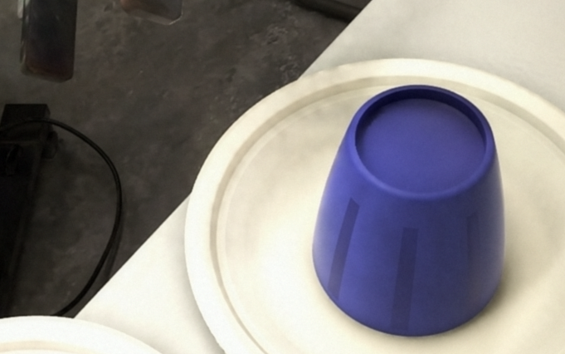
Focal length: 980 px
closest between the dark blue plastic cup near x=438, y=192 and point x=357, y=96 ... The dark blue plastic cup near x=438, y=192
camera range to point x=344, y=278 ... 0.38 m
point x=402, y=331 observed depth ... 0.39 m
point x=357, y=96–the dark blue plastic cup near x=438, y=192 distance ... 0.12 m
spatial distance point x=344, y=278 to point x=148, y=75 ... 1.28 m
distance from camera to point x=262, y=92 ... 1.59 m
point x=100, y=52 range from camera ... 1.65 m
